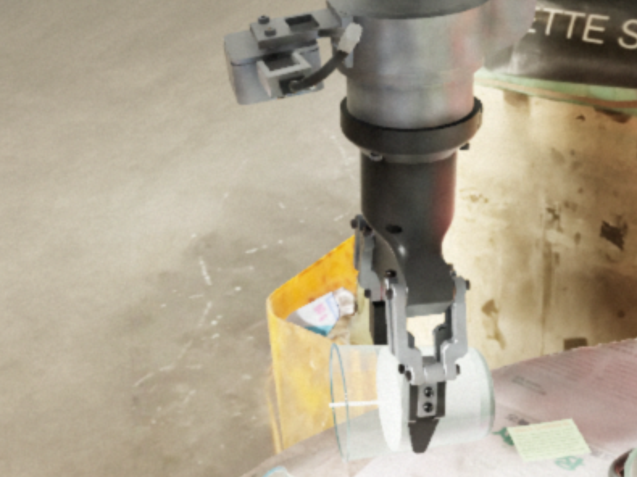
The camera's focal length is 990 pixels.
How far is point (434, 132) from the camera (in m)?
0.464
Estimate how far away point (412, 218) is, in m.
0.496
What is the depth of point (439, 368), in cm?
50.4
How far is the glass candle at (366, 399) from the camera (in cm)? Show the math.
Actual size: about 6.3 cm
Opposite edges: (360, 345), (374, 457)
Apparent size = sqrt((374 - 360)^2 + (457 - 345)^2) = 113 px
Distance from the camera = focal length * actual size / apparent size = 990 * 6.3 / 113 = 55.2 cm
